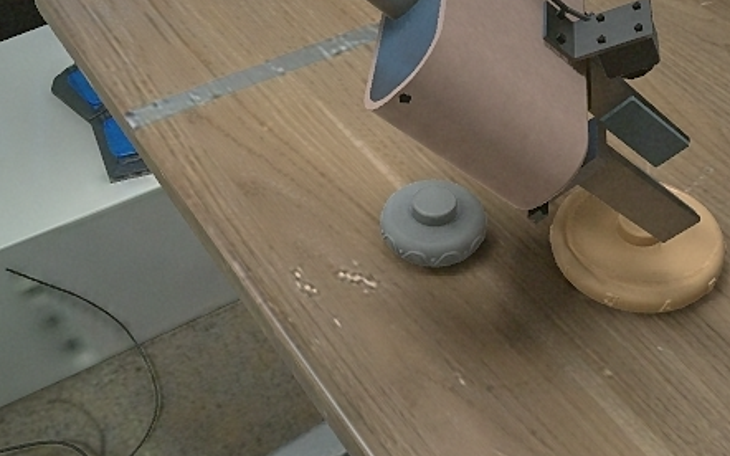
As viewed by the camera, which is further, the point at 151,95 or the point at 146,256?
the point at 146,256

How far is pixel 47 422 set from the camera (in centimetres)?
150.6

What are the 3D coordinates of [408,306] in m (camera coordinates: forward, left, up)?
(0.523, -0.023, -0.041)

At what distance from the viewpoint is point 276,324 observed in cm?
51.7

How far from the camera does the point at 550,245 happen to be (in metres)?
0.550

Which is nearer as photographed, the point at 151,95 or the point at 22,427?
the point at 151,95

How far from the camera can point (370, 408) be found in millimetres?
479

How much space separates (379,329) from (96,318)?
1084 mm

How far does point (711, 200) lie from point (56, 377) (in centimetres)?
121.4

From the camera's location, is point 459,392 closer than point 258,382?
Yes

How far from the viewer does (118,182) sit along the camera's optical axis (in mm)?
1417

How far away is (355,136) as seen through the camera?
0.619 meters

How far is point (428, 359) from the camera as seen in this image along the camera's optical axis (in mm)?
498

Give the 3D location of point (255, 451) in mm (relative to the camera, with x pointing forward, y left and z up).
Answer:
(1459, 161, -329)

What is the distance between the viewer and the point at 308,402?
59.72 inches

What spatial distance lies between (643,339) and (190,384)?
1138mm

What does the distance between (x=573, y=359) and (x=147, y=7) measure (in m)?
0.414
